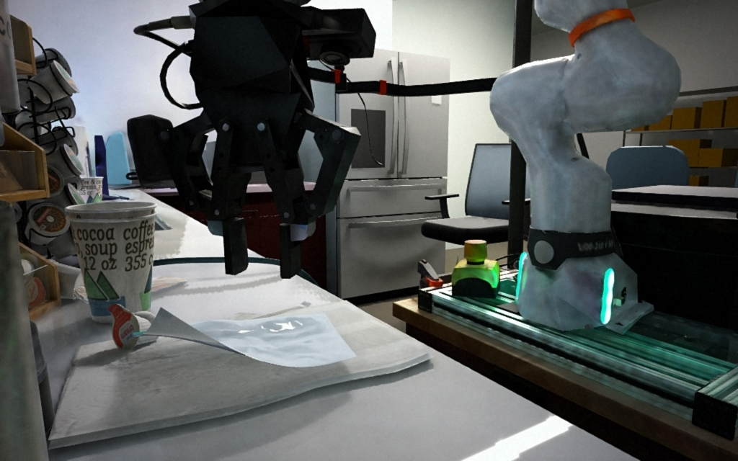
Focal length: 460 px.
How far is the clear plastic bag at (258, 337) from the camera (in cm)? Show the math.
True size ≈ 18.7 cm
Edge pixels: (133, 333), (344, 341)
Size in the image = √((344 - 133)² + (341 - 333)²) = 211 px
Distance = focal length × true size / size in the image = 460 × 18.7 / 211 = 40.8 cm
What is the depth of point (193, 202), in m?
0.311
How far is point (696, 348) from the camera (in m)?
0.599
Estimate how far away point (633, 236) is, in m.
0.769
